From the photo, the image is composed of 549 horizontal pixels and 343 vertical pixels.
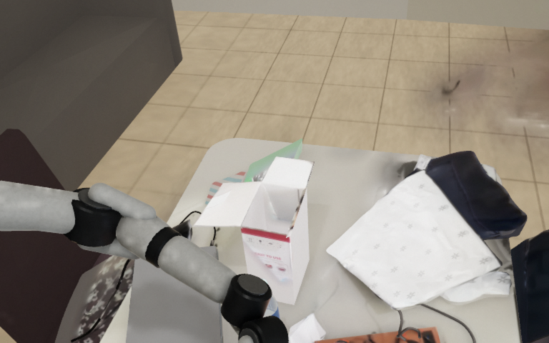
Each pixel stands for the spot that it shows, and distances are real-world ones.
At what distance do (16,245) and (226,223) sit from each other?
2.473ft

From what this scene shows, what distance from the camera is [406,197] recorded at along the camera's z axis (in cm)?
135.5

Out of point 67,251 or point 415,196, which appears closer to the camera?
point 415,196

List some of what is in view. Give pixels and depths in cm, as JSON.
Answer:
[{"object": "white open carton", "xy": [268, 204], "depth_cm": 121.5}, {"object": "white printed sheet", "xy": [419, 225], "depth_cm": 130.3}]

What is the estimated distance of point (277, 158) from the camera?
47.58 inches

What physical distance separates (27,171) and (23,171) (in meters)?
0.013

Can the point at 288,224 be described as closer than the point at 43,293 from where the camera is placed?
Yes

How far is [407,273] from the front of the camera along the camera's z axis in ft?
4.056

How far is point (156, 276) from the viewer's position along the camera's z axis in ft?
4.116

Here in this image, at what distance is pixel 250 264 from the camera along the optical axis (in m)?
1.156

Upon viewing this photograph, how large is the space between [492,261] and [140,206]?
85.1cm

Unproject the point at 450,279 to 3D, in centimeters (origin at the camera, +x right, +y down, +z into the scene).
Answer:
(41.0, 25.0, 120.2)

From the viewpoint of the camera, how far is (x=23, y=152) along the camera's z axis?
1546mm

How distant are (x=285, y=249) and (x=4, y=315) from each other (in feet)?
2.853

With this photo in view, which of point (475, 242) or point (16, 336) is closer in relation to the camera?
point (475, 242)

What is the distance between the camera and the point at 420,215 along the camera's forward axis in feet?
4.319

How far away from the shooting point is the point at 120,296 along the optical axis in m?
1.572

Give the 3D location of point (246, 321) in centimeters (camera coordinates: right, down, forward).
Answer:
(-4.0, 21.4, 74.0)
